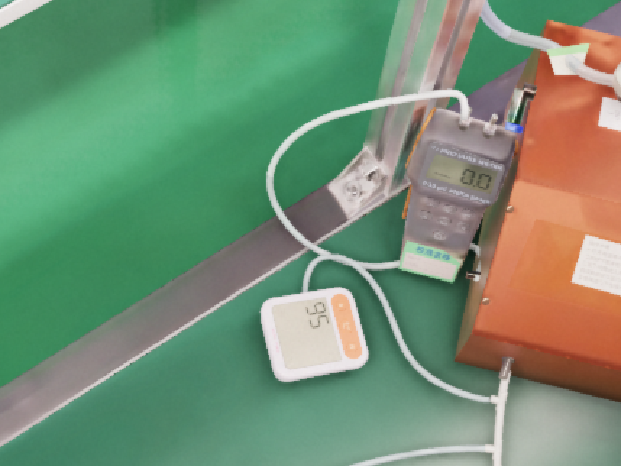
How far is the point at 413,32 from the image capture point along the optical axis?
0.90 meters

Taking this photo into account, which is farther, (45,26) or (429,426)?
(45,26)

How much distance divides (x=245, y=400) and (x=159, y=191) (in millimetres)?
201

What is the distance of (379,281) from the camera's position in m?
1.08

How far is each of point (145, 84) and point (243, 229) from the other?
0.17 meters

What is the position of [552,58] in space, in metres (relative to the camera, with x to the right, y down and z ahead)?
(0.180, -0.130, 0.956)

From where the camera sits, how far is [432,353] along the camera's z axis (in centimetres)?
106.6

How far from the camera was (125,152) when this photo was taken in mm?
1119

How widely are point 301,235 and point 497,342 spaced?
0.20 metres

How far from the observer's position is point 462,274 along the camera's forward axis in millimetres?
1093

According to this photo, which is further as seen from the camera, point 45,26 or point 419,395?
point 45,26

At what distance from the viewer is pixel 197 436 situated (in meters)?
1.03

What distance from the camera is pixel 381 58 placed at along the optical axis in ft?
3.85

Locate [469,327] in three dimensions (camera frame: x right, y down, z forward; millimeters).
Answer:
(125, 74, 1006)

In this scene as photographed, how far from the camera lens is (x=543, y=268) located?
96.8 cm

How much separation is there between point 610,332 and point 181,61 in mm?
452
